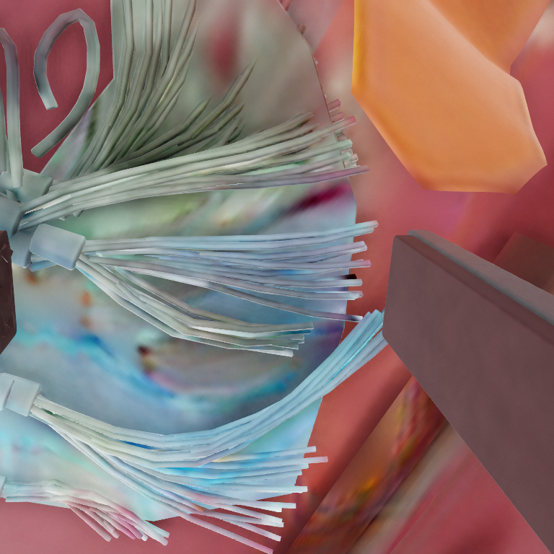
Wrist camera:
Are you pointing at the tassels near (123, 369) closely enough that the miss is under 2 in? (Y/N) Y
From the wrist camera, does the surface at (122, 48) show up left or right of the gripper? Easy: left.
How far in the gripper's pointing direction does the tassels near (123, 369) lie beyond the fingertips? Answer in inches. 1.2 in ahead.
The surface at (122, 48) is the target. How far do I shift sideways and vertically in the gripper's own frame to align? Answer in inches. Aligning the claw with the surface at (122, 48) in the gripper's frame takes 0.7 in to the left and 1.6 in up.
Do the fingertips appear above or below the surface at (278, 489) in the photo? The fingertips appear above the surface at (278, 489) in the photo.
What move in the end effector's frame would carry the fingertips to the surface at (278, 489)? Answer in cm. The fingertips will meet the surface at (278, 489) after a gripper-frame move of 2.0 cm to the right, 6.8 cm down and 2.9 cm forward.
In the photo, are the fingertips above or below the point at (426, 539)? In the photo, the fingertips are above the point at (426, 539).
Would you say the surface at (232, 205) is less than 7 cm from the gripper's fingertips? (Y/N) Y
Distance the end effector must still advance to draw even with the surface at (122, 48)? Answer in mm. About 31 mm along the axis.
